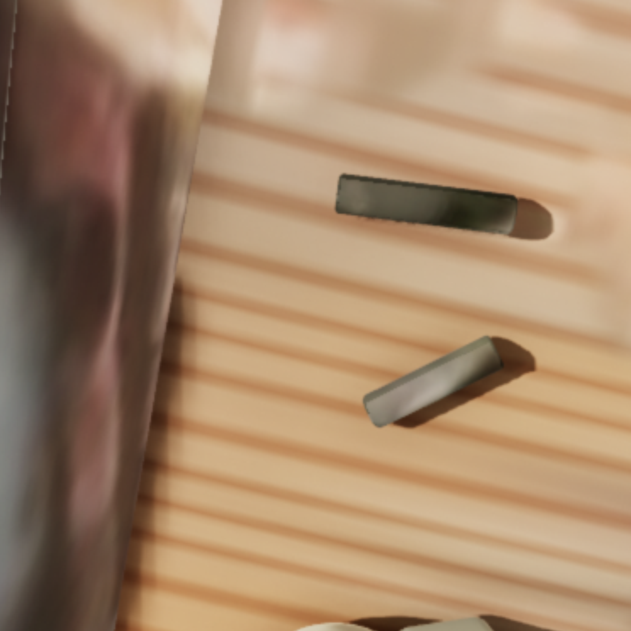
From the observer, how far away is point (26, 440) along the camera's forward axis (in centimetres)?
4.7

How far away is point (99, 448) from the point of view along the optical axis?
67 millimetres

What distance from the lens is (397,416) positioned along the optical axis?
8.6 centimetres

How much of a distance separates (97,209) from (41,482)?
0.018 metres

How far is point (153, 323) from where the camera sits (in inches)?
3.10

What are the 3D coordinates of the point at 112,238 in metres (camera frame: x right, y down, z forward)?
(-0.014, -0.005, 0.057)

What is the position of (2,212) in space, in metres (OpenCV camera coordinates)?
(-0.014, -0.005, 0.037)

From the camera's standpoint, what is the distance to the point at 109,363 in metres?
0.064

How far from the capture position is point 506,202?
8.0 cm

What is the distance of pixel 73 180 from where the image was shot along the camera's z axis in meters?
0.046

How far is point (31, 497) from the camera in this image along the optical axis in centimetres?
5.1

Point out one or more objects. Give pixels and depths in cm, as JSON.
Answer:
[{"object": "small dark rods", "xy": [406, 199], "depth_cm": 8.0}]
